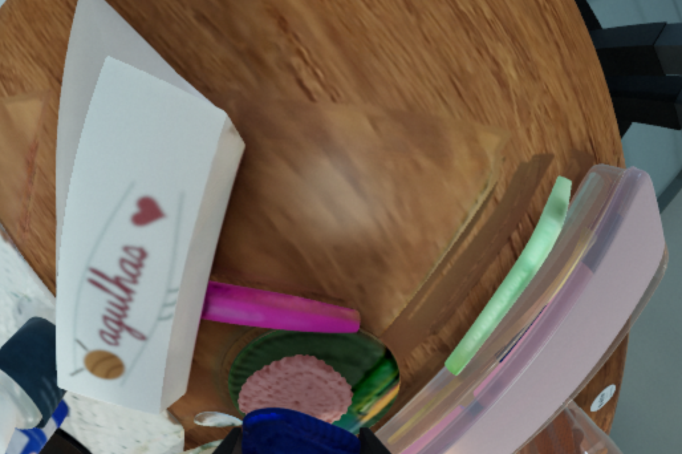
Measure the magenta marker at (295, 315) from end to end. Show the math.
Real span ≈ 5.9 cm
Edge pixels: (204, 299), (359, 327)
Span in the image = √((359 − 204)² + (327 − 299)²) = 158 px
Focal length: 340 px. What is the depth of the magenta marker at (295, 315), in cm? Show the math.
Distance = focal length × real span ÷ span in the image = 340 × 5.9 ÷ 158 = 12.7 cm
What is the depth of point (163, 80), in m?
0.08
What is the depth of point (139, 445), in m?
0.17
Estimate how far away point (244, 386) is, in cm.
14.0
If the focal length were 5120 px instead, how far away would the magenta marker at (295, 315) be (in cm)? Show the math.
Distance = focal length × real span ÷ span in the image = 5120 × 5.9 ÷ 158 = 191.2 cm
